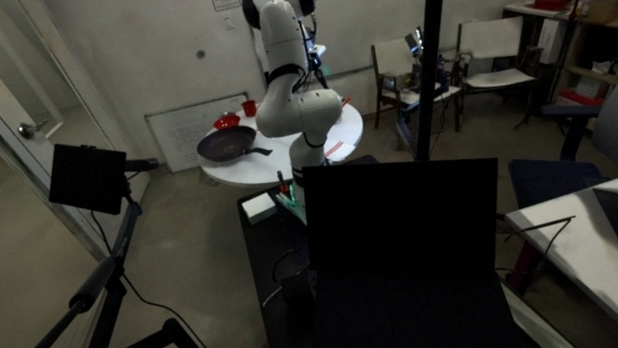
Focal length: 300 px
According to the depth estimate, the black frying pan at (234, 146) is 5.1 feet from the camera.
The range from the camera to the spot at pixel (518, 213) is 3.1 feet.
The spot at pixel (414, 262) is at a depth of 2.2 feet.
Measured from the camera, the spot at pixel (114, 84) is 7.5 feet away.
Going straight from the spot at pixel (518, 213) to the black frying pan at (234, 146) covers 4.1 feet.
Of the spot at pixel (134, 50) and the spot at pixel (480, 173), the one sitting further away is the spot at pixel (134, 50).
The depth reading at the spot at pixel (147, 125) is 8.3 feet.
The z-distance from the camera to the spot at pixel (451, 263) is 2.2 feet.
